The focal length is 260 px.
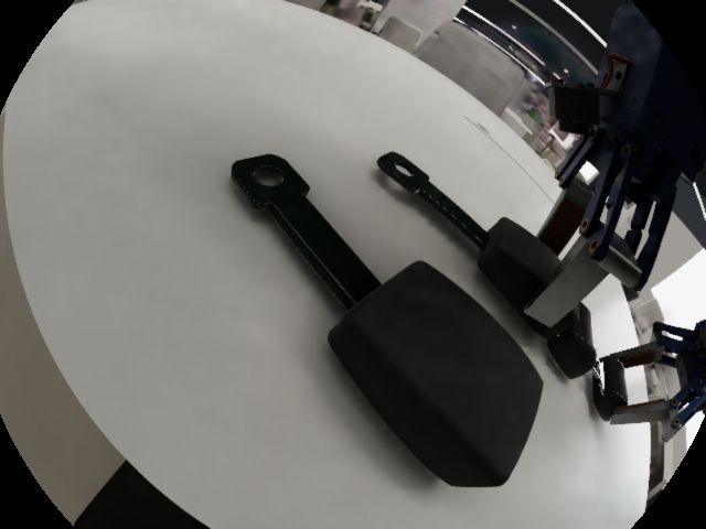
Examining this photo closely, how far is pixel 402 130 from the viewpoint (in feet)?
0.720

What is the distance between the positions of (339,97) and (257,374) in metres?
0.230

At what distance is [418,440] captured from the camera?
0.213 ft

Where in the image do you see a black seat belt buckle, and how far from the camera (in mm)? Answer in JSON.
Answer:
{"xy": [464, 430], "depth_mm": 55}

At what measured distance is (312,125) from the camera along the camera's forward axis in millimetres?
160

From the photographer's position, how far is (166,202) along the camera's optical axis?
0.283ft

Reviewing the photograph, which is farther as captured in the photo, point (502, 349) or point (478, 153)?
point (478, 153)

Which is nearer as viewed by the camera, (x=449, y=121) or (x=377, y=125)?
(x=377, y=125)

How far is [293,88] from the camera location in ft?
0.603

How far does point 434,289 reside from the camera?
0.085 metres

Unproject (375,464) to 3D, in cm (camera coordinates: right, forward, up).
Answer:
(0.7, 7.0, -6.6)

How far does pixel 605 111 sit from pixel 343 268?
149 mm

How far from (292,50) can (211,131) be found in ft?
0.815

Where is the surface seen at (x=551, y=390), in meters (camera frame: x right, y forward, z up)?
(0.130, 0.125, -0.083)

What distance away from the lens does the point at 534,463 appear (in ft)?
0.298

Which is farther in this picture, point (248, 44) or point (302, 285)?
point (248, 44)

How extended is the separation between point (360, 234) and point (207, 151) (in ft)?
0.286

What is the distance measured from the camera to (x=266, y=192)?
10.1 cm
